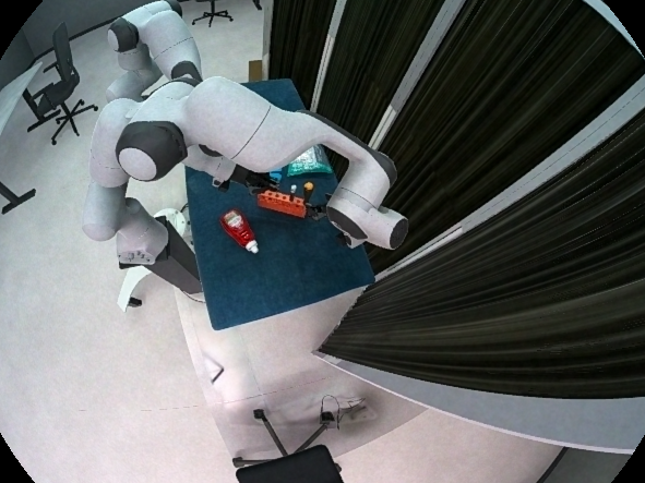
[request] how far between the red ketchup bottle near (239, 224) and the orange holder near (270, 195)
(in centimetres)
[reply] 15.0 cm
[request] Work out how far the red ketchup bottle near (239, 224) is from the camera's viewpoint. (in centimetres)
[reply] 84.1 cm
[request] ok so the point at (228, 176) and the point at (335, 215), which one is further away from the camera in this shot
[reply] the point at (228, 176)
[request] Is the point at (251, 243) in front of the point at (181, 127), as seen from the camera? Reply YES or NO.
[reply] NO
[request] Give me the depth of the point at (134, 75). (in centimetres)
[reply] 58.8 cm
